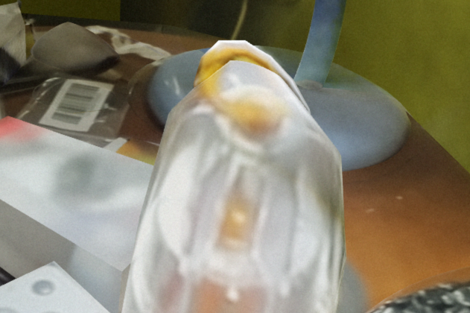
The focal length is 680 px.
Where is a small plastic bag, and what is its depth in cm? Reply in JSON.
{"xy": [92, 96], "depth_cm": 35.8}
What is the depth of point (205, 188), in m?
0.131
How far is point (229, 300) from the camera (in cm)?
13.3
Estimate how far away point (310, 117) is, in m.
0.136
